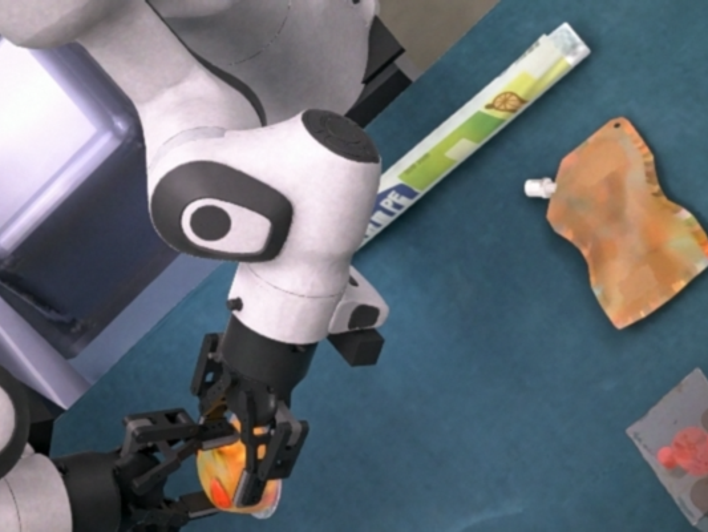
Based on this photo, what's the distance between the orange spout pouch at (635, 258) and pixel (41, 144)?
0.63 m.
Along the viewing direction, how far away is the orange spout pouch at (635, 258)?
2.92 m.
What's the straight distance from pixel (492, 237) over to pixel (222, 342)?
0.34 m.
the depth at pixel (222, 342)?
2.80 m.
